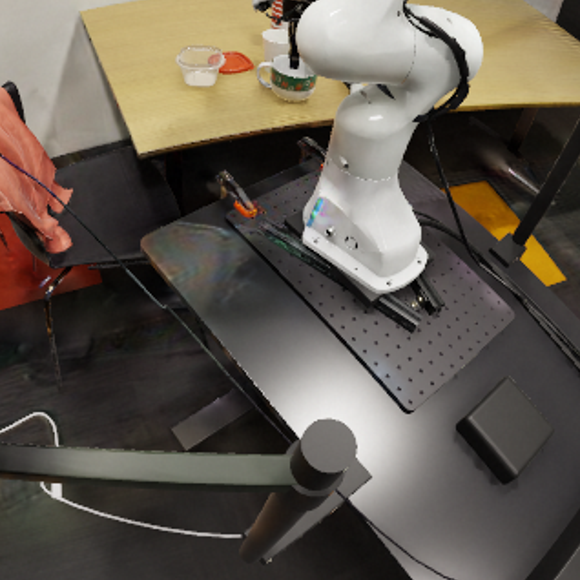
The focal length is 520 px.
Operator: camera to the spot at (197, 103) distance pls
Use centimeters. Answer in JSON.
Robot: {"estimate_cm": 122.0}
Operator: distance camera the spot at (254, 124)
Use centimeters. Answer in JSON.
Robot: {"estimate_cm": 118.8}
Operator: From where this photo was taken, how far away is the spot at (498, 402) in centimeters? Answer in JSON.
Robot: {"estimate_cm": 71.7}
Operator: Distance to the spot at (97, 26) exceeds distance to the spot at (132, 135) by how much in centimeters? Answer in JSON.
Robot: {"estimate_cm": 34.3}
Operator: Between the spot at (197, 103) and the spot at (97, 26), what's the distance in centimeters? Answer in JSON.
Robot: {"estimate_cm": 59.9}
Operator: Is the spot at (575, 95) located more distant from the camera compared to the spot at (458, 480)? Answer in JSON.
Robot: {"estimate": true}
